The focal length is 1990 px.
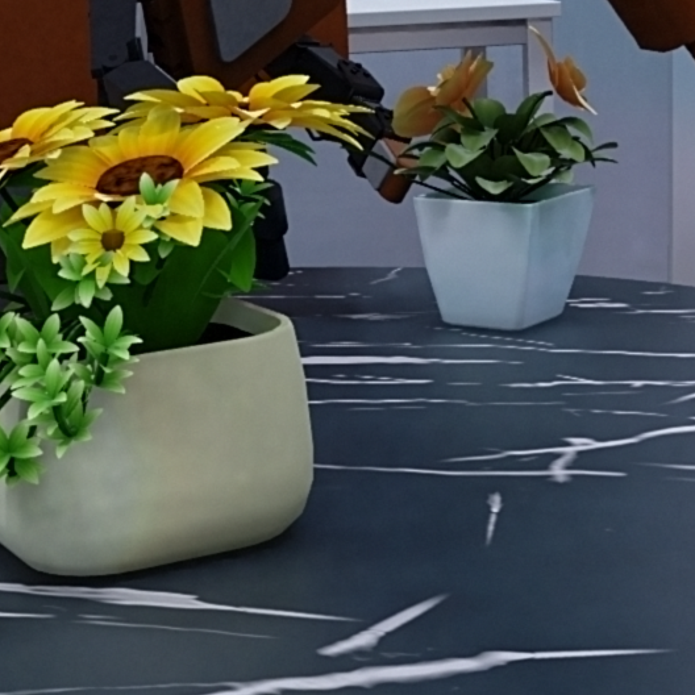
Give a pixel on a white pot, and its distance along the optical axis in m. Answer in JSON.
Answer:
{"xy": [514, 267], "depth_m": 1.016}

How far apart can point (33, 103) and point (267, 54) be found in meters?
0.206

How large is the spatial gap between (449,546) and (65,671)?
0.158 metres

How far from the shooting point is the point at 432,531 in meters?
0.717

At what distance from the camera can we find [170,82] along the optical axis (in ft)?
3.348

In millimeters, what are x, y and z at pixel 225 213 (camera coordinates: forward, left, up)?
(639, 39, 43)

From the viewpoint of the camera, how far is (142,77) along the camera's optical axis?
1.024 metres

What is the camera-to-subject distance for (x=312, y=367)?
3.190 ft

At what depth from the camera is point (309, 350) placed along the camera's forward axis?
100.9 cm

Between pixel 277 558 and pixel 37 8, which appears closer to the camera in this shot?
pixel 277 558

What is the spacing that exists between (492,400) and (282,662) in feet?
1.031

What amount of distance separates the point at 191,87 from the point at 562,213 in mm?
348

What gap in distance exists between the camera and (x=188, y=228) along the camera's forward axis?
630mm

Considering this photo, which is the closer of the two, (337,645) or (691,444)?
(337,645)

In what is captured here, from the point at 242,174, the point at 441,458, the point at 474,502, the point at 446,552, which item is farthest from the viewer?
the point at 441,458

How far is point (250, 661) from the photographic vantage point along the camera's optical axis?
1.978ft

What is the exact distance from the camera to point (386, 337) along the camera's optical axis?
3.383 feet

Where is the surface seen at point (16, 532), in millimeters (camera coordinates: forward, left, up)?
(677, 112, -63)
